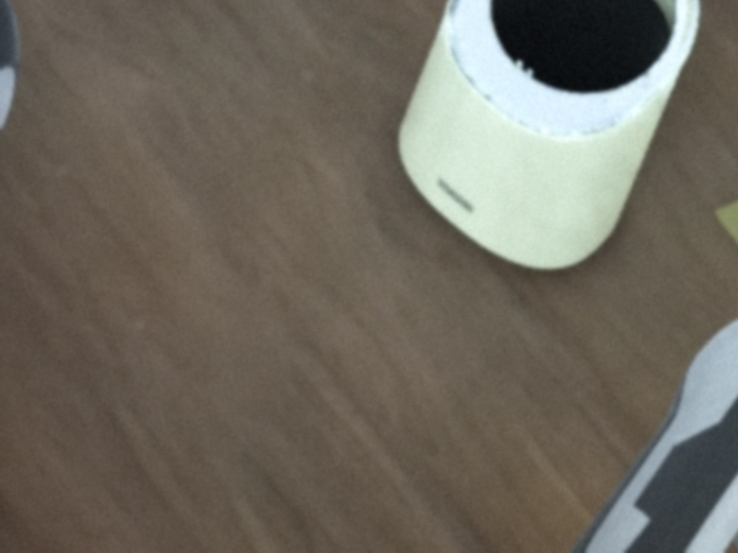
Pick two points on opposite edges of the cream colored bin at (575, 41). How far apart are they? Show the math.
Physical span ~ 12.3 cm
Opposite edges: (447, 5), (667, 99)
Apparent span = sqrt((667 - 447)**2 + (99 - 5)**2) = 239 px
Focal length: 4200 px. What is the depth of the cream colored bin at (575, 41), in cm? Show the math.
Distance from the camera = focal length * physical span / apparent span = 4200 * 12.3 / 239 = 216.2 cm
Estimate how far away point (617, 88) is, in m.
2.139
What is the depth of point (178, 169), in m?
2.296
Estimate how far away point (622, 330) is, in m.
2.266
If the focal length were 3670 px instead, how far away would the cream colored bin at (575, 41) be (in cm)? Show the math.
Distance from the camera = focal length * physical span / apparent span = 3670 * 12.3 / 239 = 188.9 cm
